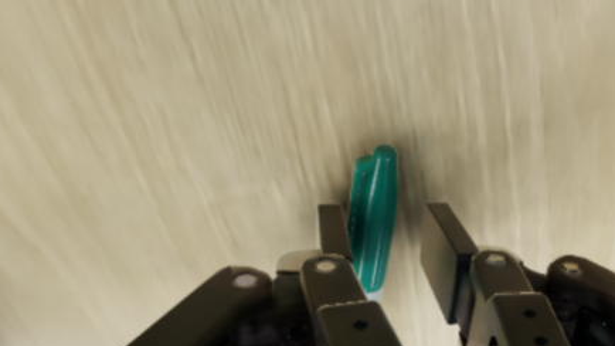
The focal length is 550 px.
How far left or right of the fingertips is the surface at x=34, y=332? Left: 5.3in
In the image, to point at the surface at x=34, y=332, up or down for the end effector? Down
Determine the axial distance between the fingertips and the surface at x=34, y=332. 0.7in
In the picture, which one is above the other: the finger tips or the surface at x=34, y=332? The finger tips
